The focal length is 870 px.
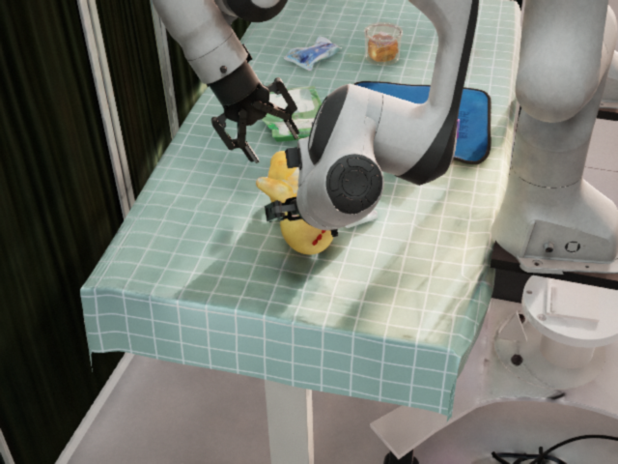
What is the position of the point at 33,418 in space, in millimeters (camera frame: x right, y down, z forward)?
(-570, 384, 1807)

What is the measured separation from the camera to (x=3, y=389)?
1680mm

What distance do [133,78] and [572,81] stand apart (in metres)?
1.207

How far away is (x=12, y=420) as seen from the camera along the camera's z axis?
1.731m

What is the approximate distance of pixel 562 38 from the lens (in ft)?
3.757

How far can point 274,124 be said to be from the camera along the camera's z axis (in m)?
1.735

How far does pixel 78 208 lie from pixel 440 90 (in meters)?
0.995

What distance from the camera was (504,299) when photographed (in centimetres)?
214.3

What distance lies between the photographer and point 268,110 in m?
1.452

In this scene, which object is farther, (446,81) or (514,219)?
(514,219)

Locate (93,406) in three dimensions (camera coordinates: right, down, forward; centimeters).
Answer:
(-50.7, 40.9, 205.2)

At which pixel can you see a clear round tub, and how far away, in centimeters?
(373, 55), 191.8 centimeters

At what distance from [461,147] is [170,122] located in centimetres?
102.5

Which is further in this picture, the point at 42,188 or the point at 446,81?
the point at 42,188

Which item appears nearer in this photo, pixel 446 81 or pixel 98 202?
pixel 446 81

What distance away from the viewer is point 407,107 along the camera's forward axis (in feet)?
3.621

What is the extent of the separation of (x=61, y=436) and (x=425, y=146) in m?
1.227

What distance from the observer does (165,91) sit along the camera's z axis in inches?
92.97
